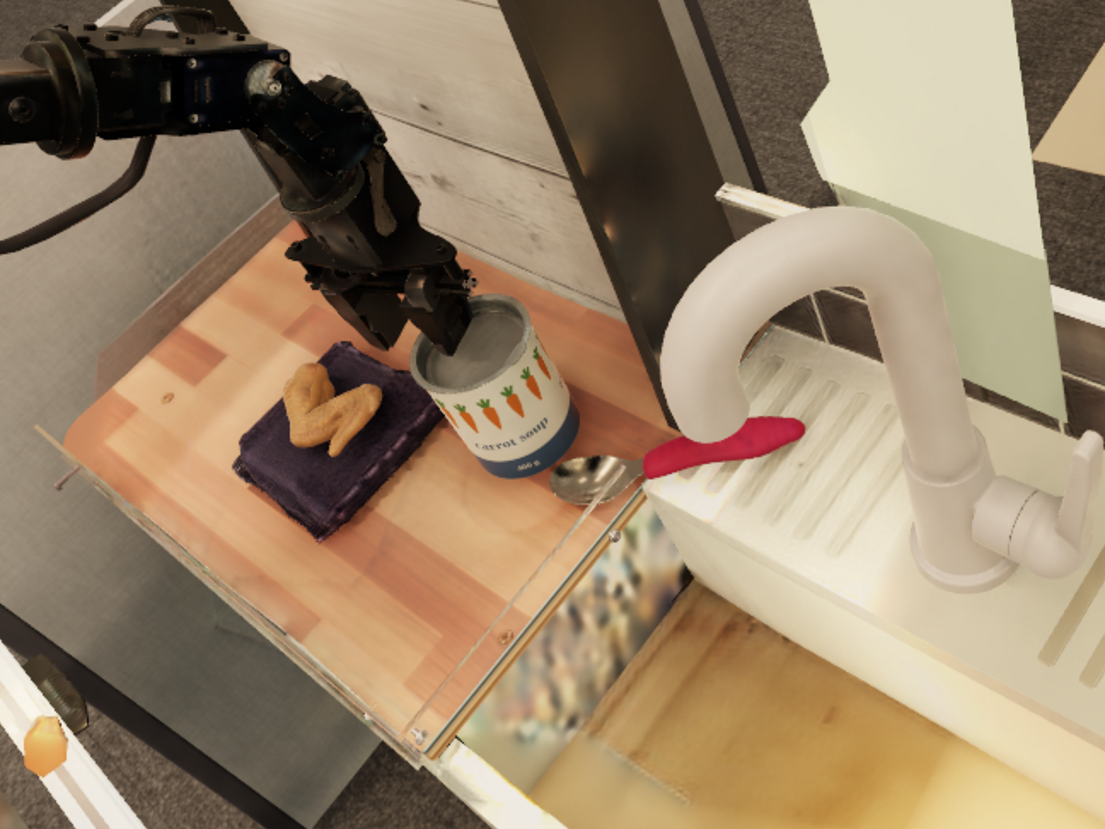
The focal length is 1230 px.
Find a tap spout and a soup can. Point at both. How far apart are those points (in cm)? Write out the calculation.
Tap spout: at (706, 321), depth ≈ 39.2 cm
Soup can: at (500, 427), depth ≈ 62.0 cm
Gap across the image ≈ 11.3 cm
Depth gap = 62.0 − 39.2 = 22.8 cm
Straight-line distance = √(gap across the image² + depth gap²) = √(11.3² + 22.8²) = 25.4 cm
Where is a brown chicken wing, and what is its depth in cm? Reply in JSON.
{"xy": [318, 418], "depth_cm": 68.4}
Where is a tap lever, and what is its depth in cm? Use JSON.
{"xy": [1059, 546], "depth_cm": 47.4}
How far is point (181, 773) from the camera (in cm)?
122.7
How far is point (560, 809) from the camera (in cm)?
62.4
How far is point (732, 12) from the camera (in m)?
1.84
